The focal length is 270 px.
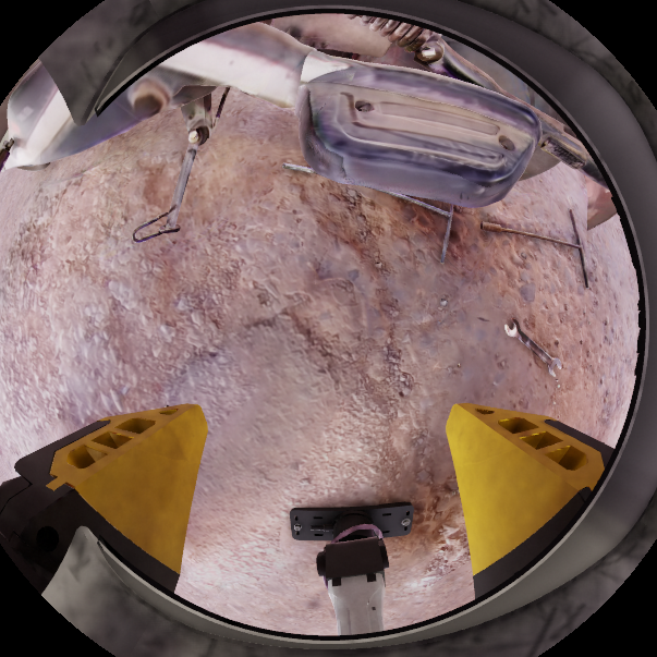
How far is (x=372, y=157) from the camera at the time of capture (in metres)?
0.144

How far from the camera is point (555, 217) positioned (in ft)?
1.288

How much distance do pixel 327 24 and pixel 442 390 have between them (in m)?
0.475

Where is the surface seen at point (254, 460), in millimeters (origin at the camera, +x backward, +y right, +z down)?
(-368, -112, 200)

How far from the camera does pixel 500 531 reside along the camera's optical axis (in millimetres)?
50

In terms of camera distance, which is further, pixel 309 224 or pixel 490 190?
pixel 309 224

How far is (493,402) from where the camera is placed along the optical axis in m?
0.384

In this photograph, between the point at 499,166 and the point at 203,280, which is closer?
the point at 499,166

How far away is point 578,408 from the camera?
0.378 meters

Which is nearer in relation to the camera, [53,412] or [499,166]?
[499,166]

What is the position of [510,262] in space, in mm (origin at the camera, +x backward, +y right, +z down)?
(-393, 321, -116)

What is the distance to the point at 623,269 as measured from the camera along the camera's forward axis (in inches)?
15.30

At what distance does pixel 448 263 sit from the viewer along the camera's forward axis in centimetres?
39.2

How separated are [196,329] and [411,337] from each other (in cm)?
32.9

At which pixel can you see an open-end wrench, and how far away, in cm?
(531,344), 38.0 cm

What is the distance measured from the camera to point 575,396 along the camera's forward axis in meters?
0.379

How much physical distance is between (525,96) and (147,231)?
590mm

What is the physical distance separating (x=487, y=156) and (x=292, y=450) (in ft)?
1.347
